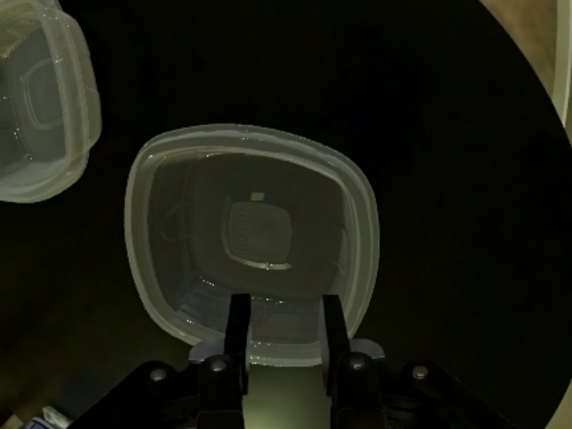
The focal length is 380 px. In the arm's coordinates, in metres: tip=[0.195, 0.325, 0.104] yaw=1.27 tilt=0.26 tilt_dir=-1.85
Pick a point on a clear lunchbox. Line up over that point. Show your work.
Clear lunchbox: pixel (15, 56)
Spot straight below the gripper: (324, 204)
Offset right in the image ≈ -0.298 m
Offset up in the image ≈ 0.128 m
Image right, in the arm's axes = (cos(yaw), sin(yaw)) = (cos(1.27), sin(1.27)) = (0.296, 0.955)
Image up, in the arm's axes = (-sin(yaw), cos(yaw)) = (-0.955, 0.296)
Move = offset right * image right + offset up * image up = -0.298 * (0.296, 0.955) + 0.128 * (-0.955, 0.296) = (-0.210, -0.247) m
Goal = tip + move = (0.195, 0.325) + (-0.210, -0.247) = (-0.015, 0.078) m
Distance to move = sqrt((-0.210)^2 + (-0.247)^2) = 0.324 m
Lined up to begin with (within 0.02 m)? 0.324 >= 0.02, so no
